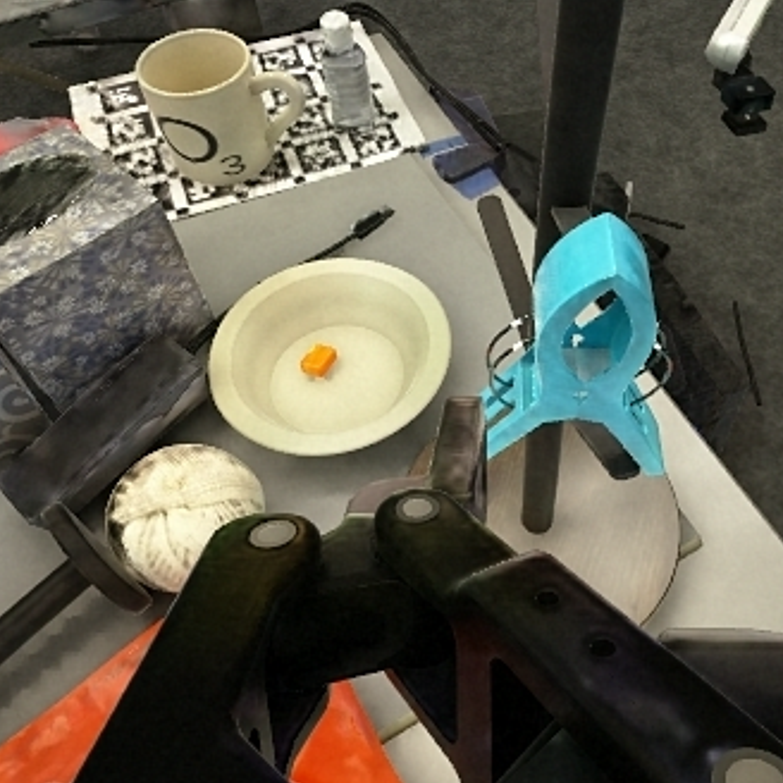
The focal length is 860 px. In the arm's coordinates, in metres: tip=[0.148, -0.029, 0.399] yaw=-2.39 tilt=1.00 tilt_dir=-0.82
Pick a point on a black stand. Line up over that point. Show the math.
Black stand: pixel (588, 32)
Going straight down, the gripper lands at: (567, 770)
Error right in the image ~ -0.012 m (measured parallel to the ground, though from here the point appears right of the landing spot)
Error up in the image ~ 0.125 m
Image right, in the arm's axes = (cos(yaw), sin(yaw)) = (cos(-2.39), sin(-2.39)) = (-0.731, -0.683)
Image up, in the arm's axes = (-sin(yaw), cos(yaw)) = (0.683, -0.731)
Move = error right * image right + error up * image up = -0.012 * (-0.731, -0.683) + 0.125 * (0.683, -0.731) = (0.094, -0.083) m
Target = tip + move = (0.148, -0.029) + (0.094, -0.083) = (0.242, -0.112) m
Length of the move = sqrt(0.094**2 + (-0.083)**2) = 0.125 m
Lined up already (within 0.02 m)? 0.125 >= 0.02, so no
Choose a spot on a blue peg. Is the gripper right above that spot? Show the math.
Blue peg: pixel (607, 397)
Going straight down, the gripper lands at: (567, 770)
Error right in the image ~ -0.002 m
Error up in the image ~ 0.055 m
Image right, in the arm's axes = (cos(yaw), sin(yaw)) = (cos(-2.39), sin(-2.39)) = (-0.731, -0.683)
Image up, in the arm's axes = (-sin(yaw), cos(yaw)) = (0.683, -0.731)
Move = error right * image right + error up * image up = -0.002 * (-0.731, -0.683) + 0.055 * (0.683, -0.731) = (0.039, -0.039) m
Target = tip + move = (0.148, -0.029) + (0.039, -0.039) = (0.187, -0.068) m
Length of the move = sqrt(0.039**2 + (-0.039)**2) = 0.055 m
Lined up (within 0.02 m)? 0.055 >= 0.02, so no
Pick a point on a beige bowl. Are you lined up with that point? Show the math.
Beige bowl: pixel (340, 416)
Going straight down, the gripper lands at: (567, 770)
Error right in the image ~ -0.146 m
Error up in the image ~ 0.209 m
Image right, in the arm's axes = (cos(yaw), sin(yaw)) = (cos(-2.39), sin(-2.39)) = (-0.731, -0.683)
Image up, in the arm's axes = (-sin(yaw), cos(yaw)) = (0.683, -0.731)
Move = error right * image right + error up * image up = -0.146 * (-0.731, -0.683) + 0.209 * (0.683, -0.731) = (0.249, -0.053) m
Target = tip + move = (0.148, -0.029) + (0.249, -0.053) = (0.397, -0.082) m
Length of the move = sqrt(0.249**2 + (-0.053)**2) = 0.255 m
Lined up (within 0.02 m)? 0.255 >= 0.02, so no
